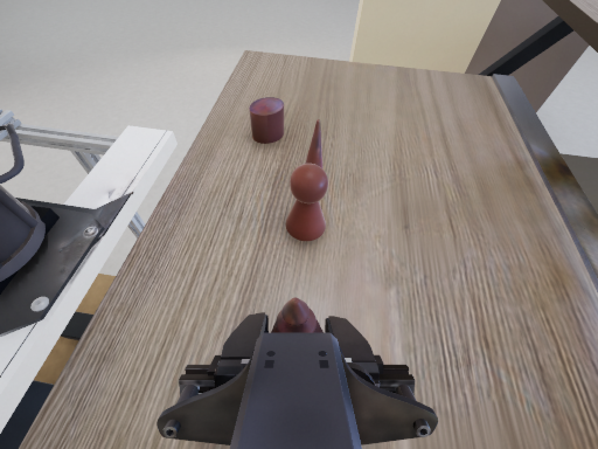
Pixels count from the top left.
Query: How far is it from the dark red cylinder at (x=271, y=116) over to the large red pawn at (x=300, y=220) in inches? No need to be exact. Return JSON.
Result: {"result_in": 5}
Query: Is it the large red pawn at (x=300, y=220) or pixel (x=451, y=216) that's closer to the camera? Return JSON.
Result: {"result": "large red pawn at (x=300, y=220)"}
Query: From where this photo was taken, how far away is the red cone at (x=313, y=153) in inches? No need to be exact. Return JSON.
Result: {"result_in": 11}
Query: how much behind pixel (x=140, y=313) is the dark red cylinder at (x=271, y=116)
In inches, please. No need to be exact. Return JSON.
Result: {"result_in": 4}
Query: does the camera sit more than 20 inches from pixel (x=505, y=240)
Return JSON.
Result: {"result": false}
Query: Determine whether pixel (x=77, y=250) is located at a distance greater than 4 inches from the camera. Return JSON.
Result: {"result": true}
